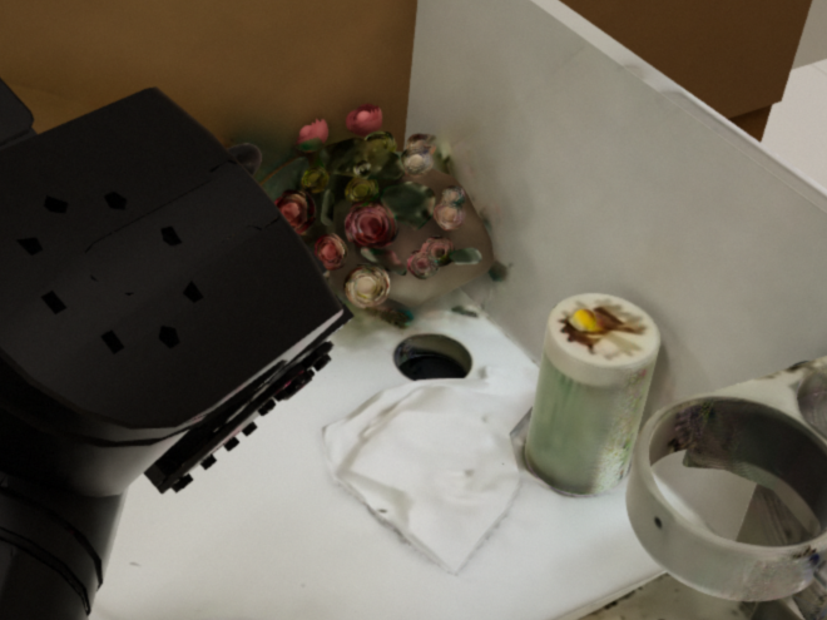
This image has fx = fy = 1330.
[request] please estimate depth for the white tissue
Use centimetres. Reply in plain English.
[reply] 80.5 cm, roughly.
[request] please estimate depth for the flower bouquet
Use centimetres. Reply in plain English.
[reply] 85.0 cm, roughly.
[request] please estimate depth for the green pillar candle
Use centimetres. Reply in plain English.
[reply] 76.0 cm, roughly.
[request] Roughly how long would you say the green pillar candle is in centimetres? Reply in plain English.
[reply] Looks like 12.5 cm.
[request] With the gripper opened to 10 cm, will the green pillar candle fit between the fingers? True or false?
[reply] true
